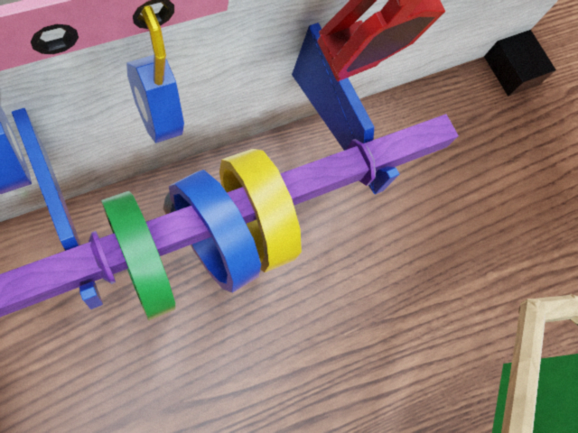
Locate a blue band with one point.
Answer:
(231, 259)

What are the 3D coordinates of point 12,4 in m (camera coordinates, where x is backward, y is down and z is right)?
(-0.131, -0.048, -0.063)

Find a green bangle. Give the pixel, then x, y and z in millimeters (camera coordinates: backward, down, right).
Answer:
(154,281), at (-251, 29, -59)

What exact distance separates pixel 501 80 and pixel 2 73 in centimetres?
37.7

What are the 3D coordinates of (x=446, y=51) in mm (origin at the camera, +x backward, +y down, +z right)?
(-429, -124, 118)

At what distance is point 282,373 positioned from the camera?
365 mm

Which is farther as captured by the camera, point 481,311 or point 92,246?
point 481,311

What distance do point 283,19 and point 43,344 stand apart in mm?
234

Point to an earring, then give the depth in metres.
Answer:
(153, 74), 0.170 metres

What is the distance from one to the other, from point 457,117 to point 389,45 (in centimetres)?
23.3

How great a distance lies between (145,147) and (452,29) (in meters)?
0.222

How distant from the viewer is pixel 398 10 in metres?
0.199

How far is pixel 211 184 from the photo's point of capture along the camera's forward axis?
0.869 ft

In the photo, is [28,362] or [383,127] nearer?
[28,362]

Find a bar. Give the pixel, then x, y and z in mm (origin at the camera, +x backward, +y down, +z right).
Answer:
(306,187), at (-277, -14, 9)

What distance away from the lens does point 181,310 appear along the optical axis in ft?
1.198

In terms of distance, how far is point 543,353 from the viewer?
40.3cm

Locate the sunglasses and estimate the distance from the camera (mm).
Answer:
(392, 22), 208 mm

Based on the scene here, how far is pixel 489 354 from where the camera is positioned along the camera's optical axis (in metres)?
0.395

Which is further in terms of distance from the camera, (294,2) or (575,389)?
(294,2)

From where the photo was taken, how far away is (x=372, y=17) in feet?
0.686

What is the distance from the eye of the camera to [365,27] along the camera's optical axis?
0.696 feet
